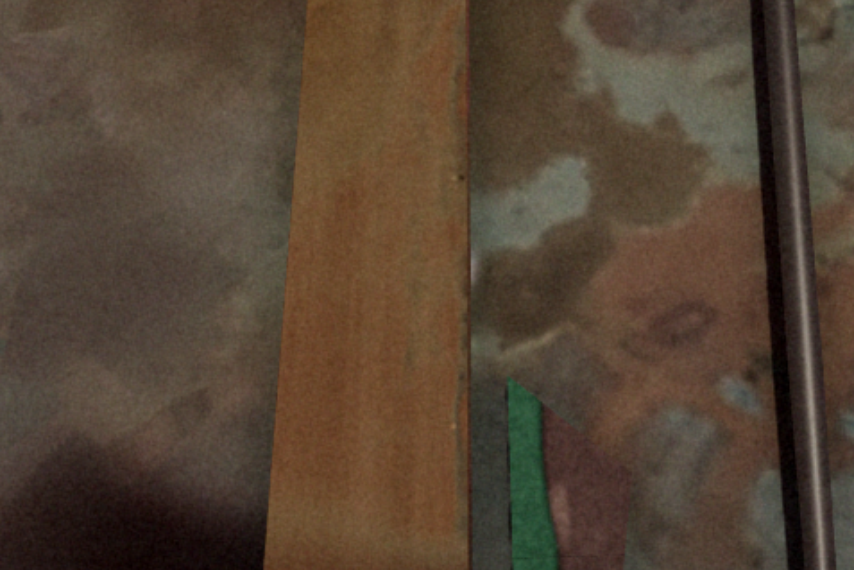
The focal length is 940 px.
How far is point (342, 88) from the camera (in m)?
0.21
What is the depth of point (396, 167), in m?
0.20
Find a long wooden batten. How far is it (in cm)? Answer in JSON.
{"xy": [382, 43], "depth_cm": 21.3}
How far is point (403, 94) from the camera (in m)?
0.21
